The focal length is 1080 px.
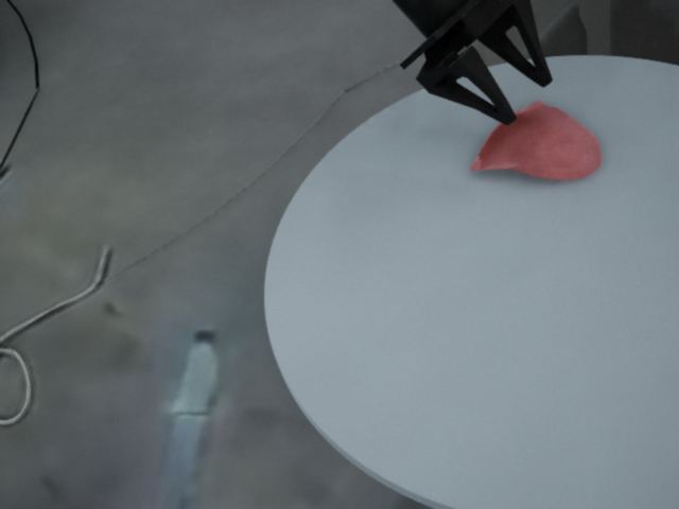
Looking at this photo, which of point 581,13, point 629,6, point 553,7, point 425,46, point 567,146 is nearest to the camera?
point 425,46

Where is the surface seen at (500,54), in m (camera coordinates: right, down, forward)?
(0.144, -0.179, 0.967)

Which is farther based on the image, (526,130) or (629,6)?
(629,6)

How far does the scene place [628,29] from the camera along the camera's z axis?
123.5cm

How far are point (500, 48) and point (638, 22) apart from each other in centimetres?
34.2

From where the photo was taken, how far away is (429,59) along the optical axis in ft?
3.083

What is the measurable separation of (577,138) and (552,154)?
35 millimetres

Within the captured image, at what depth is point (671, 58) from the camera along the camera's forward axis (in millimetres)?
1275

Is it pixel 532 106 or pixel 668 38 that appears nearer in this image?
pixel 532 106

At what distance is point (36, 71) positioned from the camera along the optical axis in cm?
234.9

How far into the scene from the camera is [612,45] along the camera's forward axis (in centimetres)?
125.5

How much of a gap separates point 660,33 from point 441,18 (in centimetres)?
44.9

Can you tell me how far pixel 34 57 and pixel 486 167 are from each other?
167.4 cm

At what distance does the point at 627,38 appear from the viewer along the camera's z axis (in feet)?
4.086

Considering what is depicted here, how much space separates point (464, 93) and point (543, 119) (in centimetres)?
8.7

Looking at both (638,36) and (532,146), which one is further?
(638,36)

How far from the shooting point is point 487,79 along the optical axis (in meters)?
0.896

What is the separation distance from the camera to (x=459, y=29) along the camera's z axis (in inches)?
35.62

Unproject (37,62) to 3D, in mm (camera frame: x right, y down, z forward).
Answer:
(-664, -424, 2376)

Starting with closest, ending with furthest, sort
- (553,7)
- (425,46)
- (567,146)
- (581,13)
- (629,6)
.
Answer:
1. (425,46)
2. (567,146)
3. (629,6)
4. (581,13)
5. (553,7)

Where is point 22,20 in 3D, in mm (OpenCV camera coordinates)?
(-731, -540, 2493)

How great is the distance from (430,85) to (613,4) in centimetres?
39.0

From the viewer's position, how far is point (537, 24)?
1487mm
